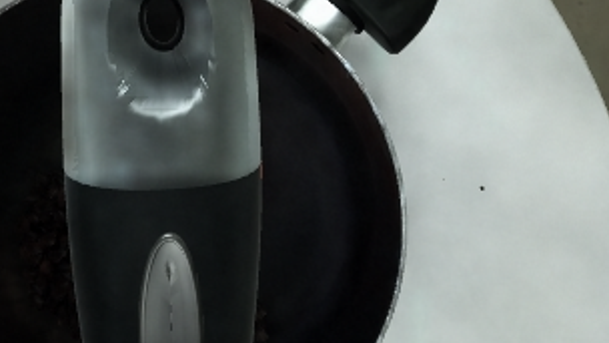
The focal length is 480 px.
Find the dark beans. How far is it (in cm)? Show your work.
Location: (59, 283)
Edge pixels: (43, 261), (59, 298)
Span in the image = sqrt((59 - 43)**2 + (298 - 261)**2) = 40 px
Real span ~ 2.6 cm
Depth = focal length * real span / span in the image = 480 * 2.6 / 40 = 31.2 cm
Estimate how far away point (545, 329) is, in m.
0.324
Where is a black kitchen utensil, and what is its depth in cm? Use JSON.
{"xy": [149, 117], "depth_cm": 6.3}
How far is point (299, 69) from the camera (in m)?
0.305
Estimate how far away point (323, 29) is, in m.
0.226
